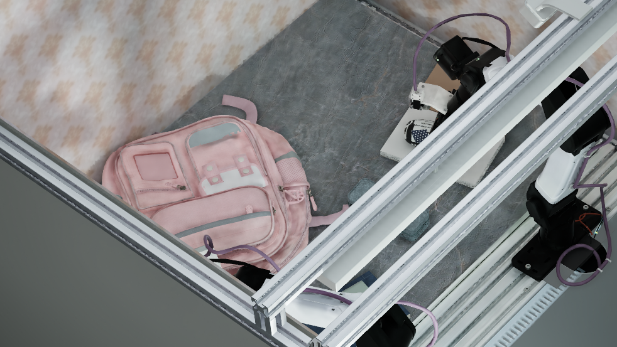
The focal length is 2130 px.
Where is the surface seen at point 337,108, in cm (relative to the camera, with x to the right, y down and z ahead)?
(5.7, -13.1, 427.8)

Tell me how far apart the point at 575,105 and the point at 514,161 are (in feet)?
0.448

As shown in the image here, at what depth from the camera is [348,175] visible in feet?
13.648

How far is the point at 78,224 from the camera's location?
3.085 m

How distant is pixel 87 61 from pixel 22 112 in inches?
6.61

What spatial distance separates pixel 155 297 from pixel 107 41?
1053mm

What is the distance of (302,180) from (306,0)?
1.706ft

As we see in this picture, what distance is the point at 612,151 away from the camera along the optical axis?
13.752ft

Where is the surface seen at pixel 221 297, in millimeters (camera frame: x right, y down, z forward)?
(-115, 164, 2807)

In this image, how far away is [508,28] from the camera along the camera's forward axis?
3910mm

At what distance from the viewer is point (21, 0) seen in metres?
3.748

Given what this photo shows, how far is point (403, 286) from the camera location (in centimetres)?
281.0

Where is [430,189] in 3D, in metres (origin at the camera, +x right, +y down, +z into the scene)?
(0.164, 0.022, 2.880)

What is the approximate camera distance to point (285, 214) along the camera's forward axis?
4.005 meters

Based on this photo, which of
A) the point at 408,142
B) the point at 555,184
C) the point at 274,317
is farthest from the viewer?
the point at 408,142

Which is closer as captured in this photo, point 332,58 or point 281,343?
point 281,343

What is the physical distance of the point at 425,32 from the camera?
4.472 m

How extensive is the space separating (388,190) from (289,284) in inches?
7.87

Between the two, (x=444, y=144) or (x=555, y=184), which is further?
(x=555, y=184)

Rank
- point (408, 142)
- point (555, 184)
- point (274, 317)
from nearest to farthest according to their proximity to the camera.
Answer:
point (274, 317)
point (555, 184)
point (408, 142)

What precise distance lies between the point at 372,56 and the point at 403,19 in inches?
6.90

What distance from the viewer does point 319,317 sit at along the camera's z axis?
343.1cm

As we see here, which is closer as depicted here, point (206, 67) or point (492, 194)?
point (492, 194)
